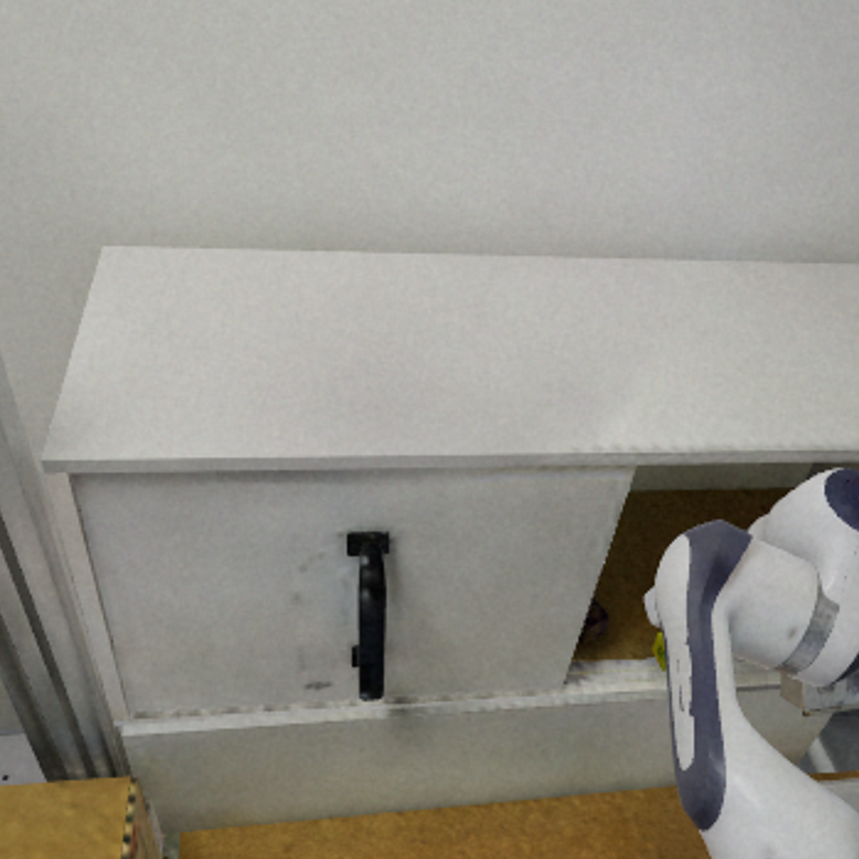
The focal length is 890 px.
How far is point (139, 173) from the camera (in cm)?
94.2
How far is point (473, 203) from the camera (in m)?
1.02
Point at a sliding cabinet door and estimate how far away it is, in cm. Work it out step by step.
Pixel: (180, 611)
Edges: (101, 593), (595, 584)
Size in pixels = sqrt((595 - 101)^2 + (593 - 584)^2) = 494 px
Actual size: about 49.0 cm
Depth = focal length * actual size / size in pixels = 890 * 49.0 / 494 = 88.3 cm
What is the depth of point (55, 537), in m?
0.77
